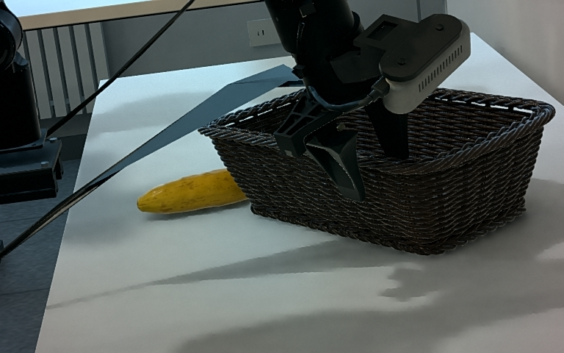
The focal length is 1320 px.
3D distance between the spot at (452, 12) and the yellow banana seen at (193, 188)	1.1 m
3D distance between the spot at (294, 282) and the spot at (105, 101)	0.8 m
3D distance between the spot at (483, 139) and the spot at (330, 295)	0.2 m
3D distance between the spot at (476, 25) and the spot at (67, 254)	1.0 m
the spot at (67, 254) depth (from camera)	1.2 m
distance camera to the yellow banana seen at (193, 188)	1.3 m
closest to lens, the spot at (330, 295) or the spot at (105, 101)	The spot at (330, 295)
